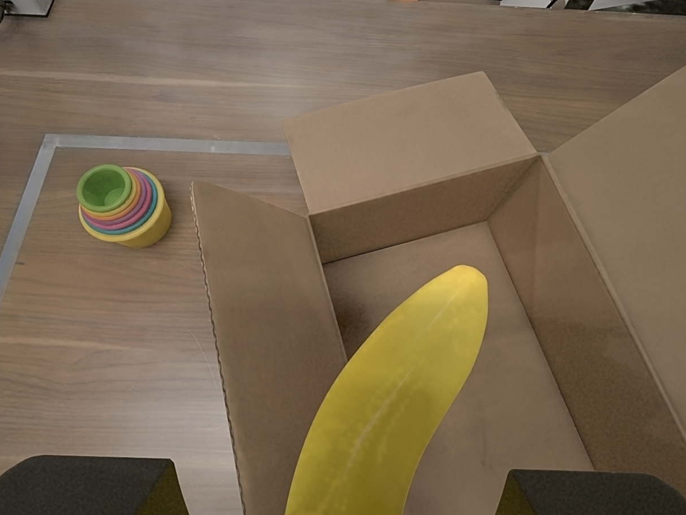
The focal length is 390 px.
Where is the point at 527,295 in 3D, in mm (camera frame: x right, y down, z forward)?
(193, 40, 402)

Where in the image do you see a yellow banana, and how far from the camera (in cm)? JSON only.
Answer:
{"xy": [389, 400], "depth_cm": 12.0}

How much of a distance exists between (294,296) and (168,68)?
1.435 feet

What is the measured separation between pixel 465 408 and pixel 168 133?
18.51 inches

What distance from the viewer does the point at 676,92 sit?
0.27m

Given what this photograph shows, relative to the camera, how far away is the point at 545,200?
0.34m

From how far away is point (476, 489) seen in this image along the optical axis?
0.36 meters

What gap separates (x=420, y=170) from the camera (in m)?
0.33

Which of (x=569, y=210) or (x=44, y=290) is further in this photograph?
(x=44, y=290)

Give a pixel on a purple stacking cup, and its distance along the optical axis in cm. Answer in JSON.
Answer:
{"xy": [123, 220], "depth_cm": 38.4}

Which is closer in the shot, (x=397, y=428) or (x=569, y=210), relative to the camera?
(x=397, y=428)

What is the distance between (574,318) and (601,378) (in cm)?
5.3

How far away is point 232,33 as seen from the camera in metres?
0.55

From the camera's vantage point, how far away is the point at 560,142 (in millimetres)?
494

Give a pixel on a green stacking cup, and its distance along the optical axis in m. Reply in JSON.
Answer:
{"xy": [115, 190], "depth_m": 0.409}

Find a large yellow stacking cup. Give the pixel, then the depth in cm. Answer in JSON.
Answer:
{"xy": [136, 239], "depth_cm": 41.0}

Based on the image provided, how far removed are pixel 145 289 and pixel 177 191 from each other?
0.12m

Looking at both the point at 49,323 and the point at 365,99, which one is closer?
the point at 365,99

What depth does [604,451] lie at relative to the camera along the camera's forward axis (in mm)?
344

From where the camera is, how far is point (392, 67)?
531mm

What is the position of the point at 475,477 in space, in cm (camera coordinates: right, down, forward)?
(12.4, 20.6, 36.1)

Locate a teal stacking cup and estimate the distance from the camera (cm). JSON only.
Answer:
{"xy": [151, 211], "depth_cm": 40.0}
